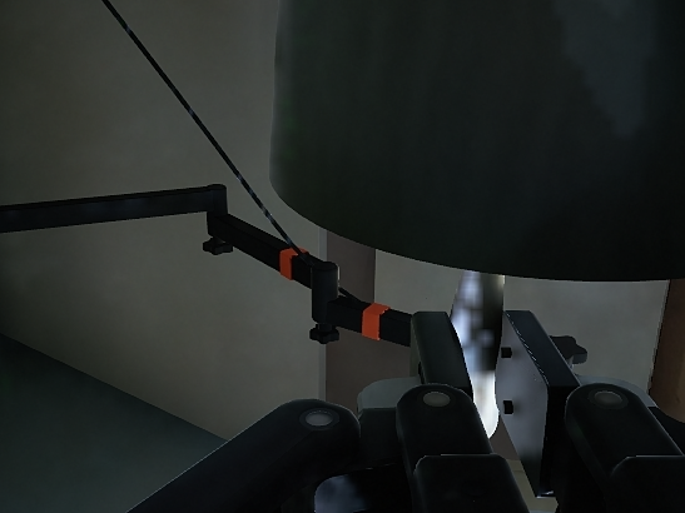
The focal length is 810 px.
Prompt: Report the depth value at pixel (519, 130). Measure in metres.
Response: 0.08 m

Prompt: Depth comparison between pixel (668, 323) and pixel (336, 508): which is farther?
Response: pixel (668, 323)

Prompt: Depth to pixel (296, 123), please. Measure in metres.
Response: 0.10 m

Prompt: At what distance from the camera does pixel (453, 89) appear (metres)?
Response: 0.08 m

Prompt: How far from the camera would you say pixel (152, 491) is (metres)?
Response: 1.88 m

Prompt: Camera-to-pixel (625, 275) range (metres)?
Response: 0.08 m

